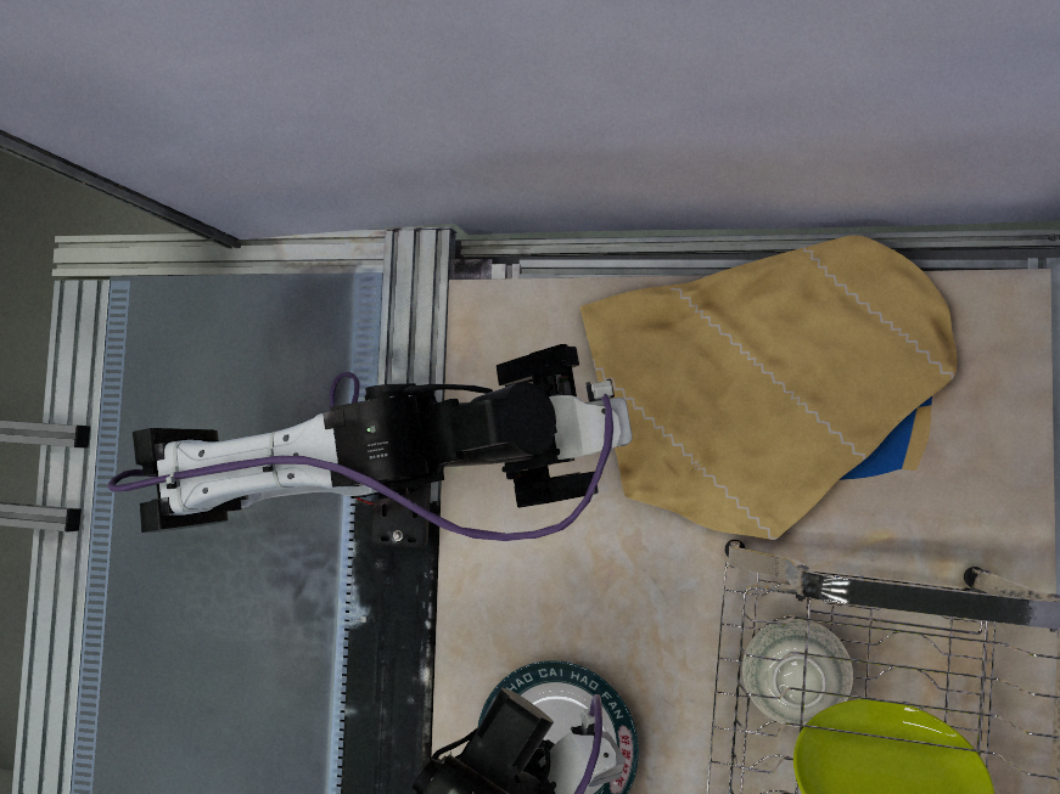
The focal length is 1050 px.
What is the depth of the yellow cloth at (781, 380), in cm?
123.3
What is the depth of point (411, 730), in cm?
131.0
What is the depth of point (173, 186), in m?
1.185
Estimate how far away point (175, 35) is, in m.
0.795
